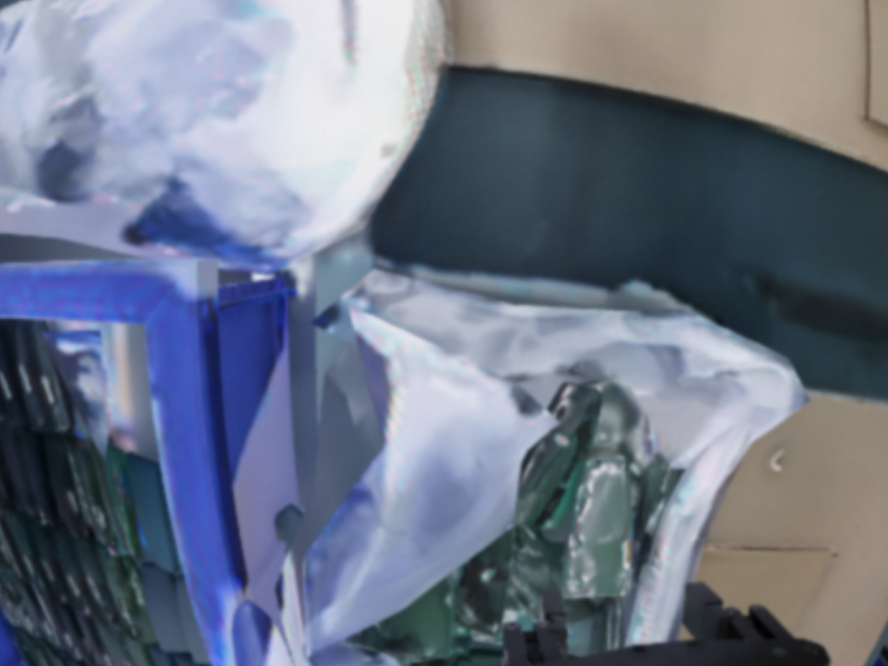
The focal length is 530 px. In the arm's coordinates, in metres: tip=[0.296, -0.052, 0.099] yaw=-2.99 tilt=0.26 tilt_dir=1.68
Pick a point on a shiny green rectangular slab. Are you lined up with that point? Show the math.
Shiny green rectangular slab: pixel (597, 541)
Going straight down, the gripper lands at: (599, 519)
Error right in the image ≈ 0.000 m
Error up in the image ≈ -0.012 m
Image right, in the arm's axes = (cos(yaw), sin(yaw)) = (cos(-2.99), sin(-2.99)) = (-0.989, -0.151)
Image up, in the arm's axes = (-sin(yaw), cos(yaw)) = (0.151, -0.989)
Move = error right × image right + error up × image up = 0.000 × (-0.989, -0.151) + (-0.012) × (0.151, -0.989) = (-0.002, 0.012) m
Target = tip + move = (0.296, -0.052) + (-0.002, 0.012) = (0.294, -0.040) m
Length of the move = √((-0.002)² + 0.012²) = 0.012 m
Lined up (within 0.02 m)? 0.012 < 0.02, so yes
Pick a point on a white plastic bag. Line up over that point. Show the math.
White plastic bag: pixel (460, 439)
Going straight down, the gripper lands at: (599, 519)
Error right in the image ≈ -0.063 m
Error up in the image ≈ 0.056 m
Image right, in the arm's axes = (cos(yaw), sin(yaw)) = (cos(-2.99), sin(-2.99)) = (-0.989, -0.151)
Image up, in the arm's axes = (-sin(yaw), cos(yaw)) = (0.151, -0.989)
Move = error right × image right + error up × image up = -0.063 × (-0.989, -0.151) + 0.056 × (0.151, -0.989) = (0.071, -0.046) m
Target = tip + move = (0.296, -0.052) + (0.071, -0.046) = (0.367, -0.098) m
Length of the move = √(0.071² + (-0.046)²) = 0.085 m
Lined up already (within 0.02 m)? 0.085 ≥ 0.02, so no
